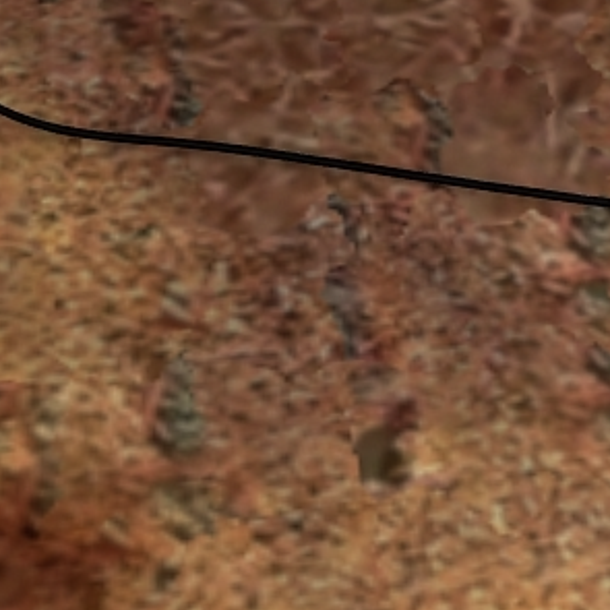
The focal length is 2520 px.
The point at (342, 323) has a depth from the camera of 1.6m.
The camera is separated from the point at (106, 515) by 1.5m.
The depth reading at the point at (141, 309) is 1.6m.
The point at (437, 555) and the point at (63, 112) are 0.4m apart.
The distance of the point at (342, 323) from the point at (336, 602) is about 0.2m.
